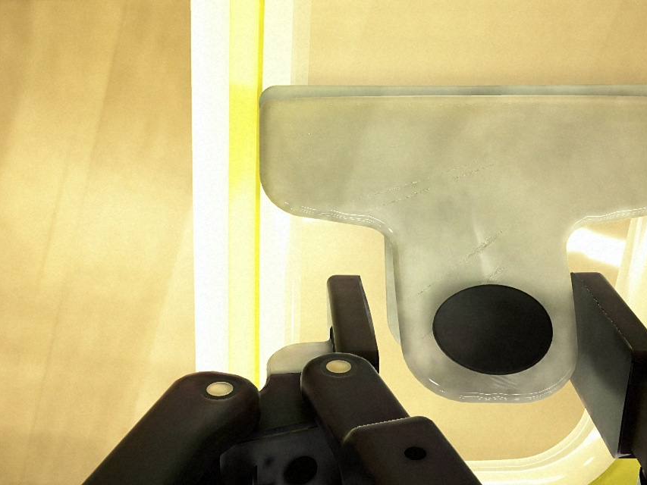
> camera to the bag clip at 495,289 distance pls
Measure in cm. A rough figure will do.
Close to 16 cm.
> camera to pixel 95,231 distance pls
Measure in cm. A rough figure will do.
Close to 20 cm.
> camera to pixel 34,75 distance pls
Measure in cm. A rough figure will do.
Close to 19 cm.
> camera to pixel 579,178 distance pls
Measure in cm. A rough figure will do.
Close to 17 cm.
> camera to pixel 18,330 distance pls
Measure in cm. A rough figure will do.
Close to 21 cm.
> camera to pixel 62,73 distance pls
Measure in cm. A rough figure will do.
Close to 19 cm.
